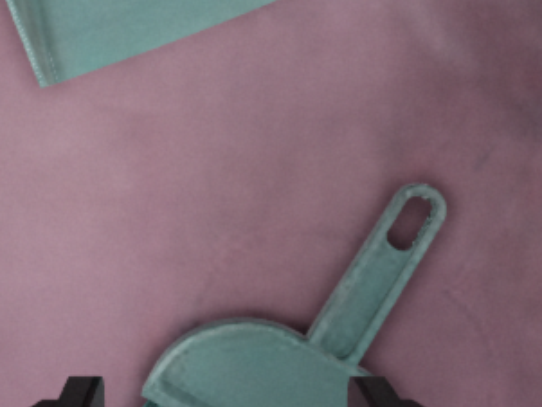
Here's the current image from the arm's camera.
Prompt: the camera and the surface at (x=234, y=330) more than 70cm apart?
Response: nope

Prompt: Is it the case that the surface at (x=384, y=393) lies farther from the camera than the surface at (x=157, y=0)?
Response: nope

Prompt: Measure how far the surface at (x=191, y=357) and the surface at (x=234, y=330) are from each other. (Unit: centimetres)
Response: 2.2cm

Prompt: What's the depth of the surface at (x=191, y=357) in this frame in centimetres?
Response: 32.3cm

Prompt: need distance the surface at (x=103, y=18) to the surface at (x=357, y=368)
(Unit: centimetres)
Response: 17.5cm

